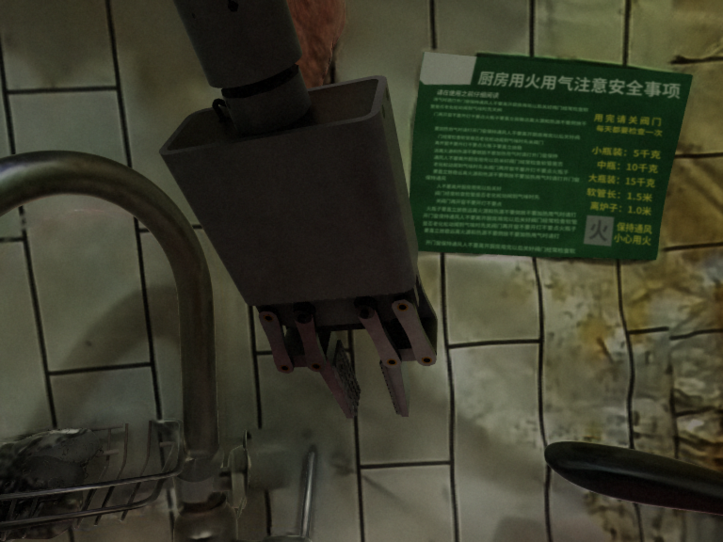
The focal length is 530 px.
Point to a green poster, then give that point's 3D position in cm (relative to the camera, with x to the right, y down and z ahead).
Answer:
(538,150), at (13.3, -9.1, 39.9)

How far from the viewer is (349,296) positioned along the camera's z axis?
0.266 metres

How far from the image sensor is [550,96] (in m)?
0.393

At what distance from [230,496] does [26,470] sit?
0.408 feet

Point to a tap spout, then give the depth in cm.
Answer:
[200,394], 35.1 cm

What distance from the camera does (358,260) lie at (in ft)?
0.816

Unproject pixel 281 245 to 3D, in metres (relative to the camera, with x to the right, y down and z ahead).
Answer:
(-0.037, -0.012, 0.248)

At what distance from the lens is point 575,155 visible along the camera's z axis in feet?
1.324

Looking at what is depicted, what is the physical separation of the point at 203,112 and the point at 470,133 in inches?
8.34

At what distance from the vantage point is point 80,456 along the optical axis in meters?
0.344

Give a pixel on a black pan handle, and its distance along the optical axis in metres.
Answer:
(671, 486), 0.309 metres

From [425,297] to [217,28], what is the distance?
0.588 feet

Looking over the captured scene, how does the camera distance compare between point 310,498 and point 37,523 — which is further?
point 310,498

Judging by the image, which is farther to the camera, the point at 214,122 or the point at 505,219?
the point at 505,219

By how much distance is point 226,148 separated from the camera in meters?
0.215

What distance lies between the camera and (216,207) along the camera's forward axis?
0.237 meters

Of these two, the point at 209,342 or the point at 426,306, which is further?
the point at 209,342

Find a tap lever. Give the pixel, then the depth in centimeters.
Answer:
(302,538), 36.4 centimeters

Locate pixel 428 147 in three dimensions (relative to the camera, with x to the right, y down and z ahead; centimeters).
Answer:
(5.0, -9.1, 39.0)

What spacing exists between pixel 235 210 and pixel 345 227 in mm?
50

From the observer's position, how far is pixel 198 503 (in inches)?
13.79
